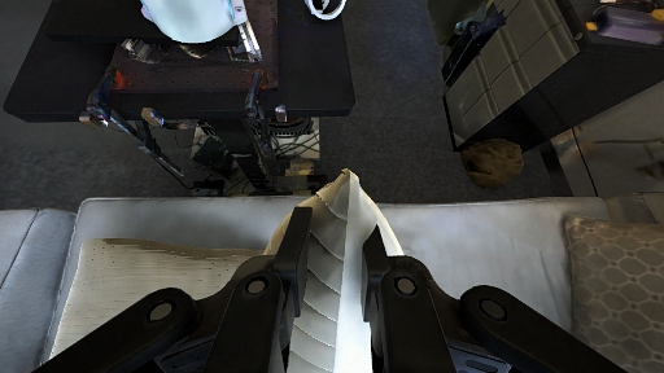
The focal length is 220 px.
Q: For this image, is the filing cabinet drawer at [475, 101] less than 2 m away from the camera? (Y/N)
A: Y.
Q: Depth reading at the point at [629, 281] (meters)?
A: 0.580 m.
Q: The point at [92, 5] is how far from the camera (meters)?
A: 0.408 m.
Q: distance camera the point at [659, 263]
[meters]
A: 0.557 m.
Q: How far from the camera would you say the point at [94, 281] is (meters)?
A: 0.456 m.
